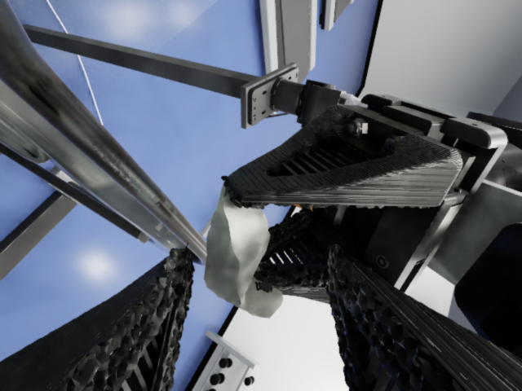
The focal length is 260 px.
### With a tolerance of 1.7 centimetres, is the gripper pointed at the point at (237, 179)?
Nope.

### Am I, at my fingertips, closer than 10 centimetres to the point at (5, 37)?
Nope.

### I need to line up with the point at (475, 202). How far sideways? In cm, please. A rough figure will do. Positive means right.
10

### Along the approach axis, how far is the point at (475, 202) ahead of the jaws? In cm, please. A rough figure will do.
2

### Quick check: fingertips to the point at (237, 179), along the approach axis, how far? In cm, please. A rough figure will do.
1

